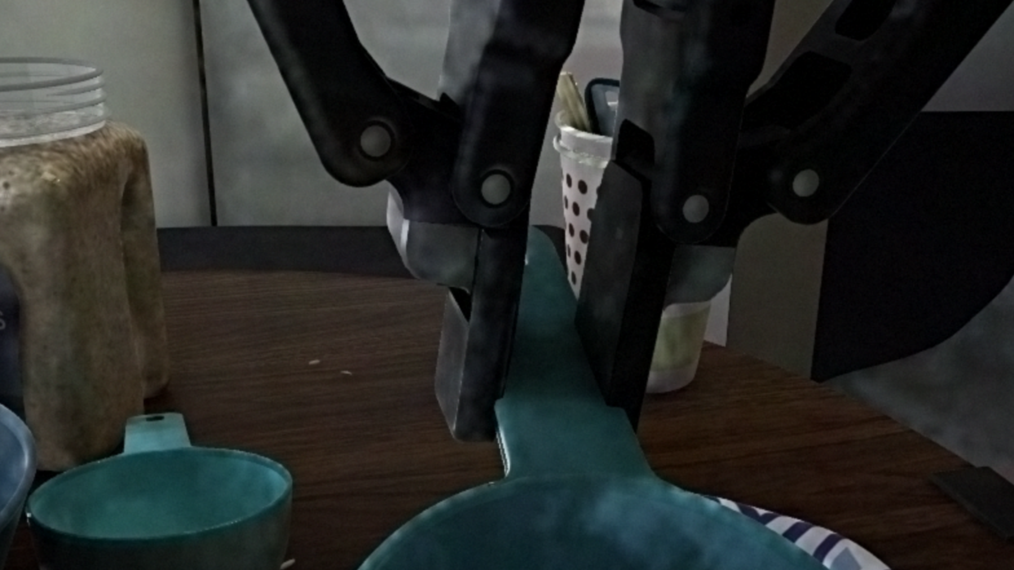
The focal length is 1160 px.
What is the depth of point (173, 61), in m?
1.932
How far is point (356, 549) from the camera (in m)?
0.409
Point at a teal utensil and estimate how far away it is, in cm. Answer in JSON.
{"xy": [92, 526], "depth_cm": 39.4}
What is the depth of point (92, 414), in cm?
45.7
